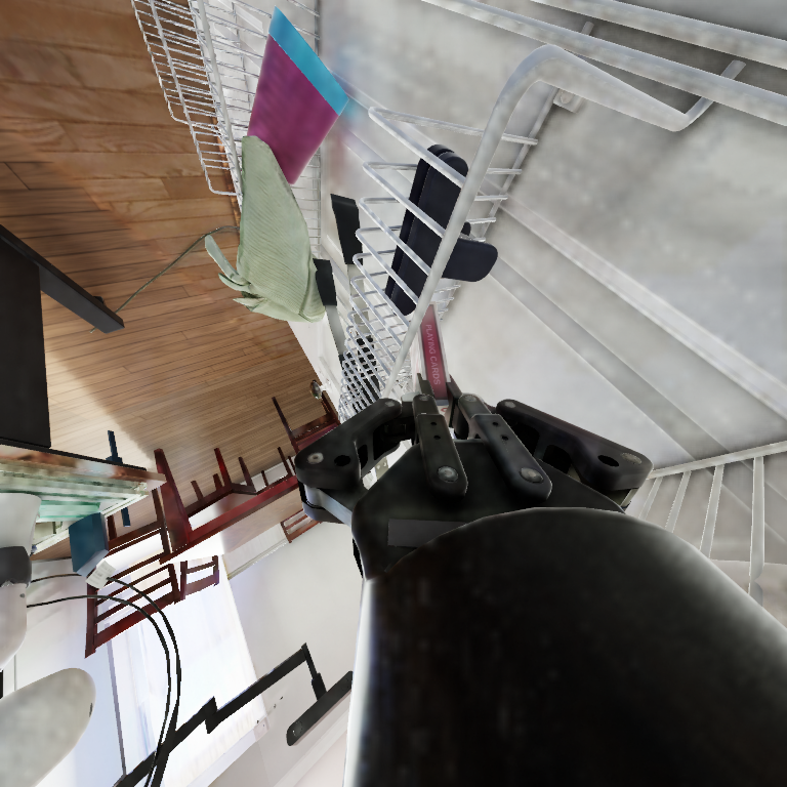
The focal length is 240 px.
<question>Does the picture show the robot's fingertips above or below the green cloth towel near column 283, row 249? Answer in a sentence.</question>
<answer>In the picture, the robot's fingertips are below the green cloth towel near column 283, row 249.</answer>
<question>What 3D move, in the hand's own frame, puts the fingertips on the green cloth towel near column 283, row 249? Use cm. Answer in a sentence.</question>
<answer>It needs 16.0 centimetres to the left, 9.9 centimetres up and 18.9 centimetres forward.</answer>
